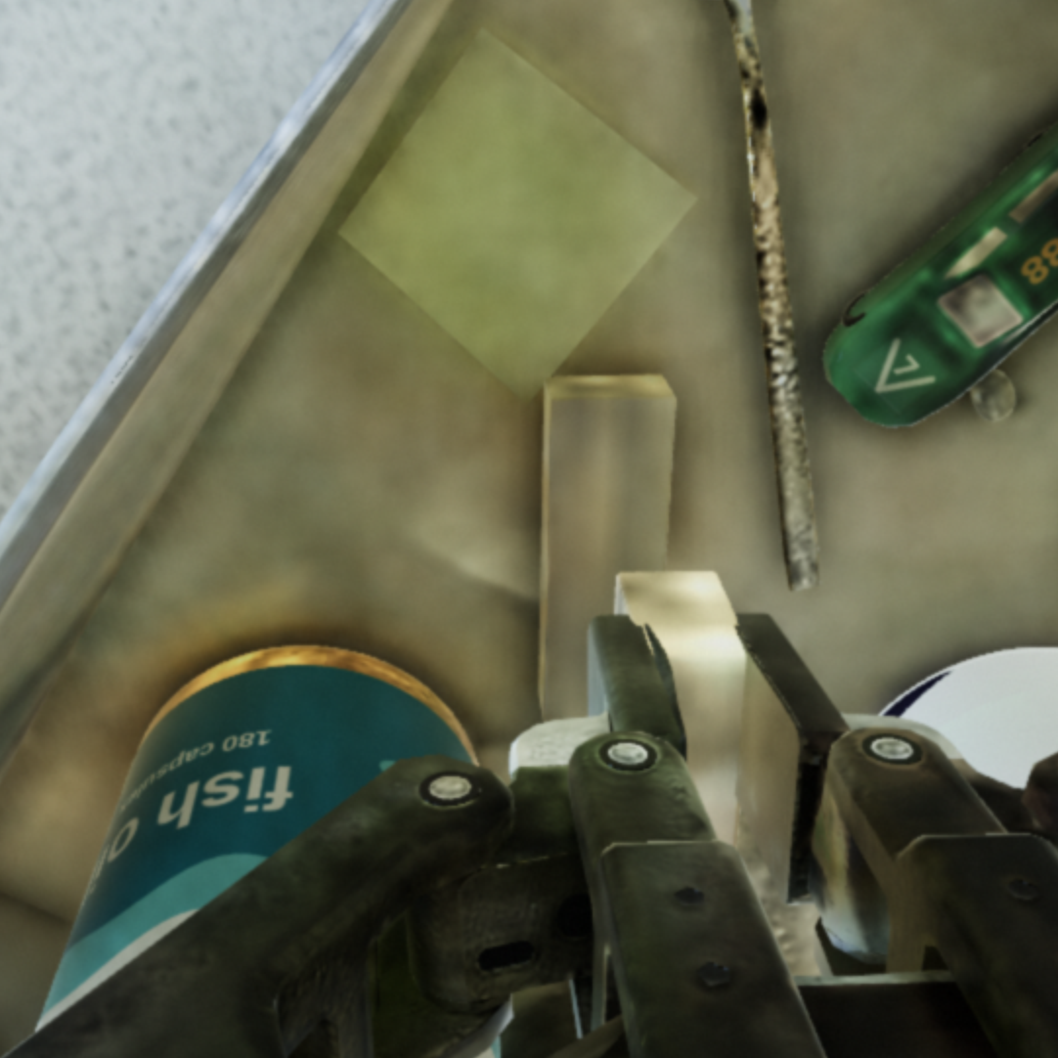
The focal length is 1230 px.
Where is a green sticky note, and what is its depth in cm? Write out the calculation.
Location: (501, 233)
Edges: (407, 134), (612, 301)
Span in pixels = √((612 - 407)² + (301 - 134)²) = 264 px
Actual span ≈ 5.1 cm
Depth = focal length · actual span / span in pixels = 1230 · 5.1 / 264 = 23.8 cm
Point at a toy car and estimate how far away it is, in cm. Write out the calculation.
Location: (970, 280)
Edges: (948, 223), (1041, 326)
Span in pixels = √((1041 - 948)² + (326 - 223)²) = 139 px
Actual span ≈ 2.7 cm
Depth = focal length · actual span / span in pixels = 1230 · 2.7 / 139 = 23.9 cm
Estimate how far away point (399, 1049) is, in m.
0.12
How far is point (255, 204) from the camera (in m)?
0.13
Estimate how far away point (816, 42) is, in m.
0.23
